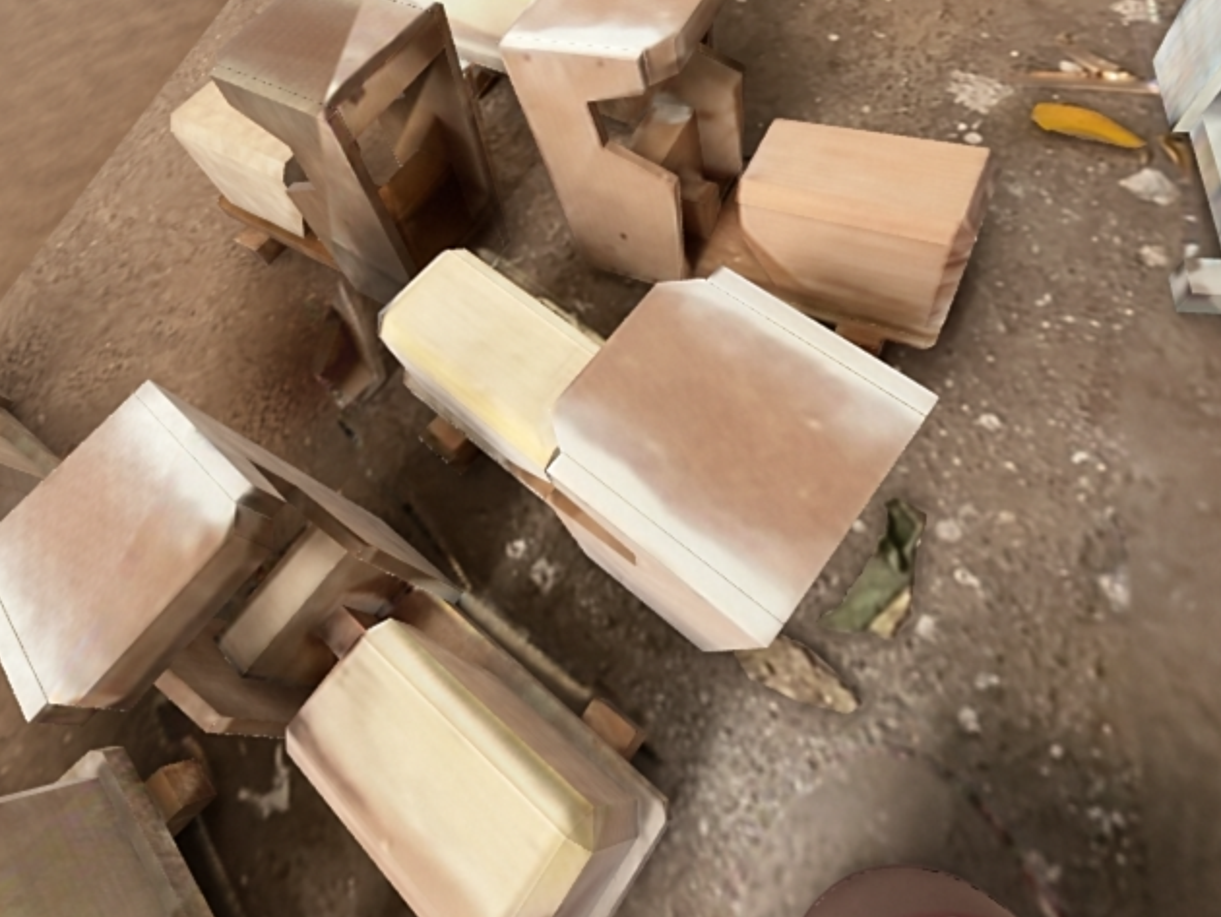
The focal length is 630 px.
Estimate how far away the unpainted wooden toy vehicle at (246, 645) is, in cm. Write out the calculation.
Physical size: about 28.6 cm
Edge pixels: (15, 506), (634, 880)
Apparent size = sqrt((634 - 15)^2 + (880 - 506)^2) = 723 px
Distance from the camera = focal length * physical size / apparent size = 630 * 28.6 / 723 = 24.9 cm
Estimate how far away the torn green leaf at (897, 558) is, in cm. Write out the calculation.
Physical size: about 7.3 cm
Edge pixels: (855, 633), (924, 513)
Apparent size = sqrt((924 - 855)^2 + (633 - 513)^2) = 138 px
Distance from the camera = focal length * physical size / apparent size = 630 * 7.3 / 138 = 33.3 cm
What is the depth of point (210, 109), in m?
0.441
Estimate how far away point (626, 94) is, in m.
0.293
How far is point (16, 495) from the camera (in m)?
0.391
